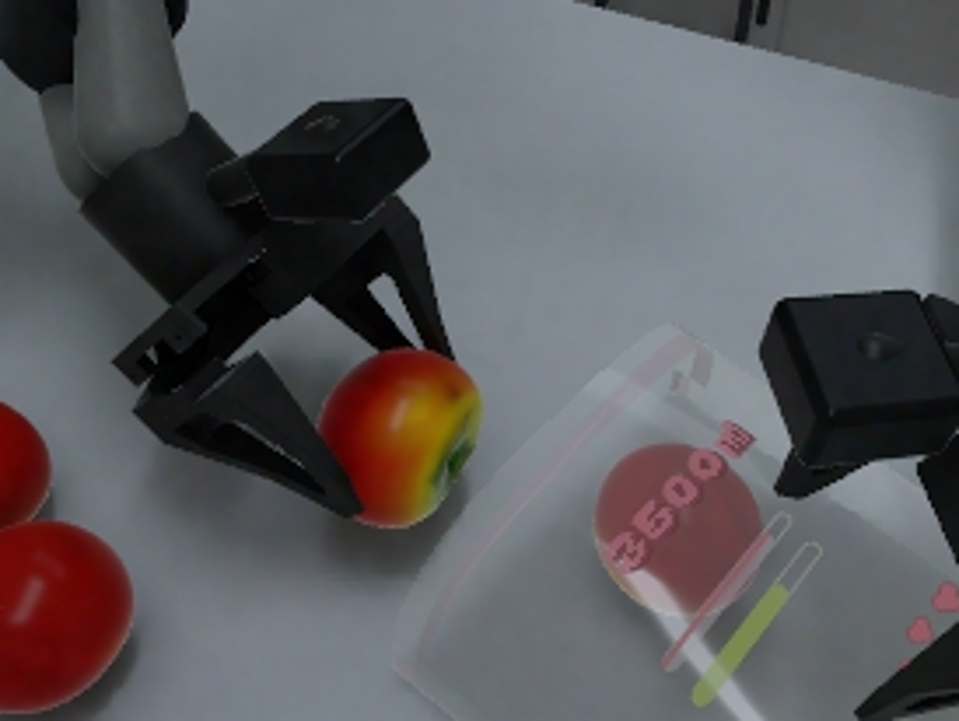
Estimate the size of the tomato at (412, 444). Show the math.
Real size ≈ 6.2 cm
Endpoints: (374, 357), (438, 503)
Size in the image = √((438 - 374)² + (503 - 357)²) = 159 px
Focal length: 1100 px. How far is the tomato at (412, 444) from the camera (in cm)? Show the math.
Distance from the camera = focal length · real size / size in the image = 1100 · 6.2 / 159 = 42.9 cm
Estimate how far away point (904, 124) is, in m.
0.701
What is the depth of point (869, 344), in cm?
27.6
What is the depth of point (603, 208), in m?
0.617
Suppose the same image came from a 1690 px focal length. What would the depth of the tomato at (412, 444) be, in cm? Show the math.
Distance from the camera = focal length · real size / size in the image = 1690 · 6.2 / 159 = 65.9 cm
